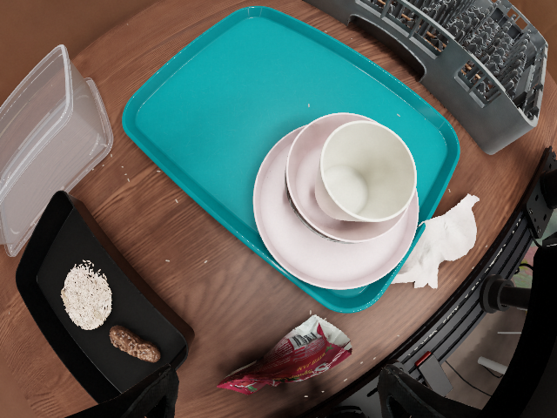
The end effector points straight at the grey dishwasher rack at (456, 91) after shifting 25.8 cm to the right and 19.4 cm up.
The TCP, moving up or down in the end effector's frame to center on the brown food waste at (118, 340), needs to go 11.8 cm down.
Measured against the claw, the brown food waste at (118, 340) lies left.
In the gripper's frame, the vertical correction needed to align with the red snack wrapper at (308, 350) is 10.8 cm down.
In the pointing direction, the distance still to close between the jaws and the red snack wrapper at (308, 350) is 12.4 cm.
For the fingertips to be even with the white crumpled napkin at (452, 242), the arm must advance 16.3 cm.
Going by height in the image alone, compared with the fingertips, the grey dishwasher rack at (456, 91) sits higher.
